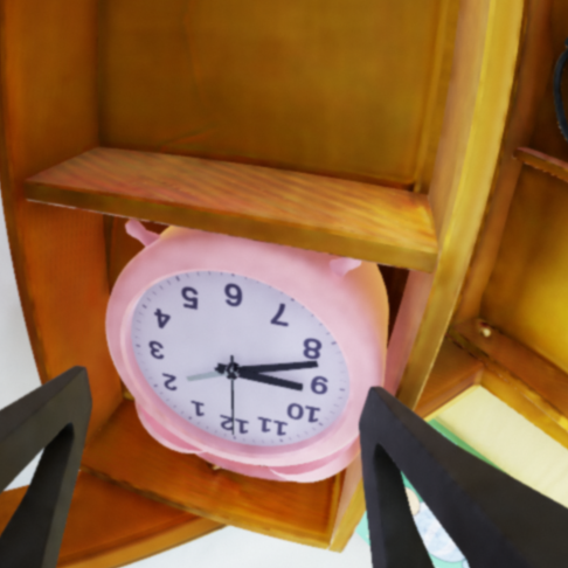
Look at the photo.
the spot at (x=6, y=164) z-depth (centimeters): 11.0
the spot at (x=268, y=215)–the spot at (x=74, y=198) distance (centimeters): 5.6
the spot at (x=74, y=198) z-depth (centimeters): 11.5
